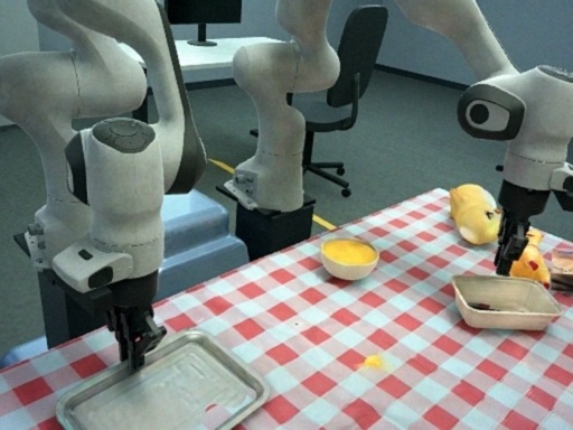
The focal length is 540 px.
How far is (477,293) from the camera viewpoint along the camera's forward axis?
40.26 inches

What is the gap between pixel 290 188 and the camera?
51.33 inches

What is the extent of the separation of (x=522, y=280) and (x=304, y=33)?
2.144 ft

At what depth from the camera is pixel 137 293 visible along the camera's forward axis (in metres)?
0.675

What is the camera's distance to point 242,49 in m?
1.159

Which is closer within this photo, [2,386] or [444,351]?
[2,386]

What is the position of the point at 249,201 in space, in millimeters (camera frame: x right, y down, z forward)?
(-93, -35, 1332)

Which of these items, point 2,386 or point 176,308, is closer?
point 2,386

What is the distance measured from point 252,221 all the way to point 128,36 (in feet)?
2.378

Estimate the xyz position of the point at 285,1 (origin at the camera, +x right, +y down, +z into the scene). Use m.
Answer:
(-0.001, -0.428, 1.079)

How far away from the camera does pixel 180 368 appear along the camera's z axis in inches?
31.00

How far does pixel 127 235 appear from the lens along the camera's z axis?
2.063ft

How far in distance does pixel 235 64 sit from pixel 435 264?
611 mm

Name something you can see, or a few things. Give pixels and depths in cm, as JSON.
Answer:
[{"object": "beige rectangular container", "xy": [508, 301], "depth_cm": 103.0}]

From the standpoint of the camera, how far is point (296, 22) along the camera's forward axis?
1.093 m

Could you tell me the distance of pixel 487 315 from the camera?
3.055 feet

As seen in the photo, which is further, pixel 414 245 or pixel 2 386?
pixel 414 245

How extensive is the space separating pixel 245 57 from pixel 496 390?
0.797 metres
